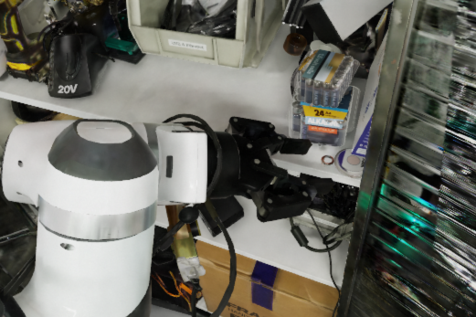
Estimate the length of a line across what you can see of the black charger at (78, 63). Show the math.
Actual span ≈ 11.0 cm
Opposite edges: (76, 97), (80, 34)
Span in the image = √((80 - 76)² + (97 - 34)²) = 63 px
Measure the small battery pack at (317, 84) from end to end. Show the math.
Actual span ≈ 7.7 cm
Opposite edges: (308, 104), (334, 52)
Span in the image = √((334 - 308)² + (104 - 52)²) = 58 px
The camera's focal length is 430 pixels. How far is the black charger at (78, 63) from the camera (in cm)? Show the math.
Depth = focal length × actual span / span in the image = 430 × 11.0 / 63 = 75.1 cm
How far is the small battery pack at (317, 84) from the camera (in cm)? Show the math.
Depth = focal length × actual span / span in the image = 430 × 7.7 / 58 = 57.1 cm
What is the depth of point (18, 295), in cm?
33.9
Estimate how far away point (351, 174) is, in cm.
53.6
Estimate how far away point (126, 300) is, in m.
0.333
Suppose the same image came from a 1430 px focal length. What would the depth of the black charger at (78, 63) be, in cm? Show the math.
Depth = focal length × actual span / span in the image = 1430 × 11.0 / 63 = 249.7 cm
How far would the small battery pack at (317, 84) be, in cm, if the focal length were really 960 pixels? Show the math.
Depth = focal length × actual span / span in the image = 960 × 7.7 / 58 = 127.4 cm
